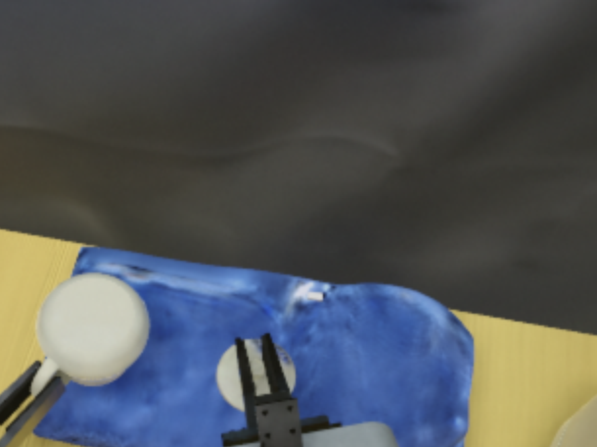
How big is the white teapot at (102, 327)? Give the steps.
True span ≈ 8.3 cm
Edges: (37, 339), (148, 319)
Span in the image = √((148 - 37)² + (339 - 319)²) = 113 px
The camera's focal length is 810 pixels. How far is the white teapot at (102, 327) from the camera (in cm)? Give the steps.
Depth = focal length × true span / span in the image = 810 × 8.3 / 113 = 59.5 cm
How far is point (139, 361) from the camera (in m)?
0.703
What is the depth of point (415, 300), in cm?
71.3
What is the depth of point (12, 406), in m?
0.609
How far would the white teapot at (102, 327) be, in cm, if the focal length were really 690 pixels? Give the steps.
Depth = focal length × true span / span in the image = 690 × 8.3 / 113 = 50.7 cm
